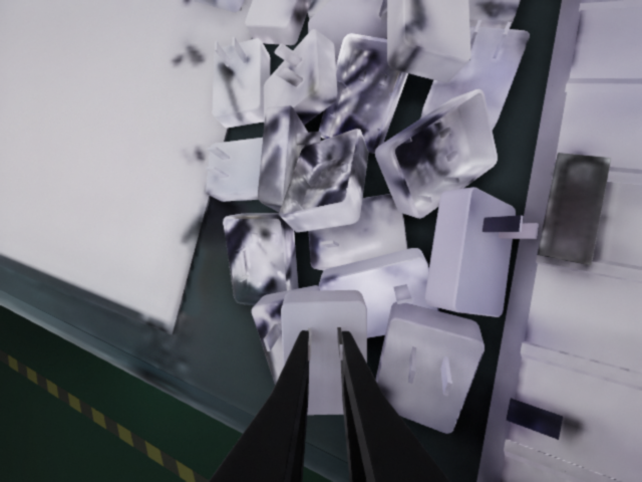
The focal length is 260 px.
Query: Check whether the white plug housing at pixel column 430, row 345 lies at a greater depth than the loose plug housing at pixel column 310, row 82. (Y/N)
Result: N
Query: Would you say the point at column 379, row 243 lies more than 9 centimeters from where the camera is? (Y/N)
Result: Y
